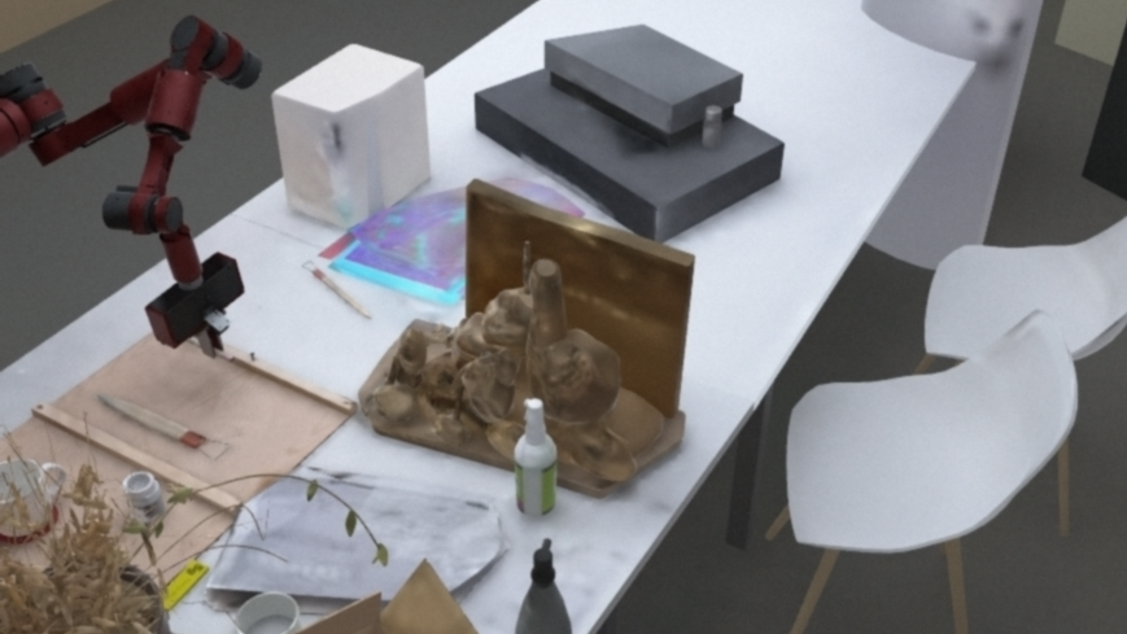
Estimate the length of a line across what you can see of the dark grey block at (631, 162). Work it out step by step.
Physical size ≈ 67.7 cm
Opposite edges: (474, 124), (753, 193)
Apparent size = √((753 - 474)² + (193 - 124)²) = 287 px
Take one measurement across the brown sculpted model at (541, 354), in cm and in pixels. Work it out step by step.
Physical size ≈ 42.9 cm
Opposite edges: (501, 469), (589, 220)
Apparent size = √((589 - 501)² + (469 - 220)²) = 264 px
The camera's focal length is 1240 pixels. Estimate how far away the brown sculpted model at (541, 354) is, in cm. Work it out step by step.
Distance = focal length × physical size / apparent size = 1240 × 42.9 / 264 = 201.5 cm
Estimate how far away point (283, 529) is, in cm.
187.3
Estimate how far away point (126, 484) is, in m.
1.867
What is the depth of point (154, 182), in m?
1.932
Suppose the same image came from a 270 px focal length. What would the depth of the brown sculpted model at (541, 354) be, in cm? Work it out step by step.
Distance = focal length × physical size / apparent size = 270 × 42.9 / 264 = 43.9 cm
